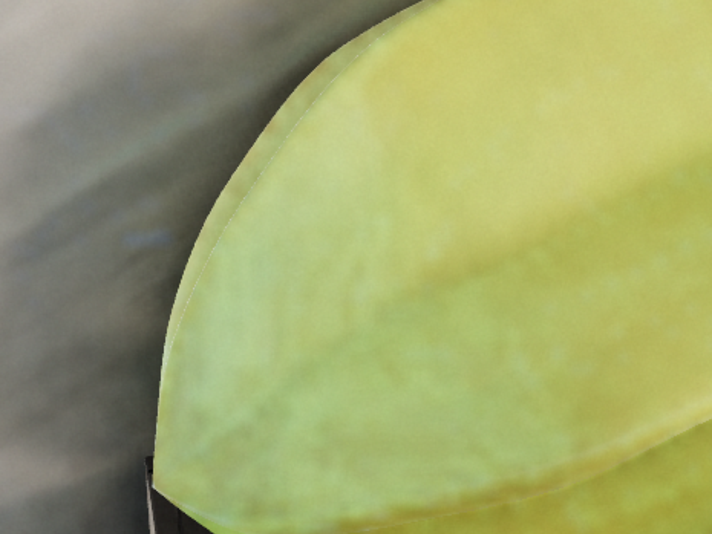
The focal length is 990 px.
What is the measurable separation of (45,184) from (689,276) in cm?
7.2

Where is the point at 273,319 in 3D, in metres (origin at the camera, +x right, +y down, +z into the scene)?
(-0.007, 0.004, 0.086)

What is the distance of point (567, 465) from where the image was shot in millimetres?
77

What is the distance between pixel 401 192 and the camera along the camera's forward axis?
0.272 ft

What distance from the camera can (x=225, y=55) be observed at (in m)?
0.113

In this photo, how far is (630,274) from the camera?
81 mm

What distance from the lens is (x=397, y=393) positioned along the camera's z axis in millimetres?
82

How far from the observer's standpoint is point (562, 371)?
78 mm

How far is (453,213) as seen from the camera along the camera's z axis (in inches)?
3.28

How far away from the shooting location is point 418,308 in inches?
3.32

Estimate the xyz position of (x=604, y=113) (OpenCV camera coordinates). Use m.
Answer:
(0.021, -0.013, 0.084)

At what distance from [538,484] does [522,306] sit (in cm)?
1.4

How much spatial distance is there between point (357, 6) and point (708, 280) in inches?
2.18
